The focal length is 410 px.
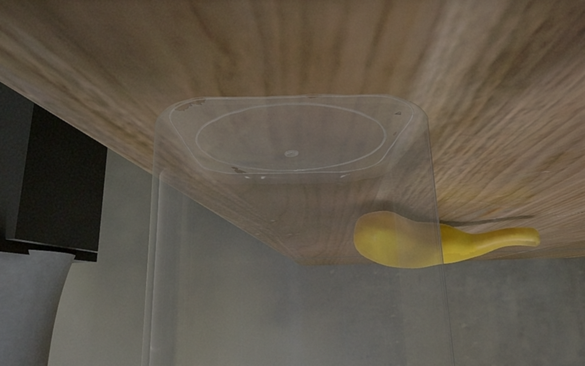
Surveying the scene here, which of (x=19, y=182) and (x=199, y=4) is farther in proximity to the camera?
(x=19, y=182)

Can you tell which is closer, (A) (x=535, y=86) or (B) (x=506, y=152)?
(A) (x=535, y=86)

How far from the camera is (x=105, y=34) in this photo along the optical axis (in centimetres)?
8.7

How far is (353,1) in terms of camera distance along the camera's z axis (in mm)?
79

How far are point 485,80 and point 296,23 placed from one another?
5.8cm

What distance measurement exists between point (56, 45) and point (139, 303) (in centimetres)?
94.5

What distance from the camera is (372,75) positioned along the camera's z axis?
0.107m

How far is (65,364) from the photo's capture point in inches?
36.16

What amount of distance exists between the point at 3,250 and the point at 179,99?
0.383m

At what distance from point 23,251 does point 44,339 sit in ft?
0.341

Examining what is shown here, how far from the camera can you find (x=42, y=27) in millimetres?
84

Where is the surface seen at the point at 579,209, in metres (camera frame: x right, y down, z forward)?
(0.212, 0.019, 0.305)

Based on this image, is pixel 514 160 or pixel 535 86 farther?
pixel 514 160

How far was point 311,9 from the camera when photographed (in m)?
0.081

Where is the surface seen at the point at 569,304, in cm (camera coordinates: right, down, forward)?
(57.8, 25.3, 86.3)

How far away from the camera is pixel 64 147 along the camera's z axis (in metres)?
0.480

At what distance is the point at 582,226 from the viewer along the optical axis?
15.80 inches
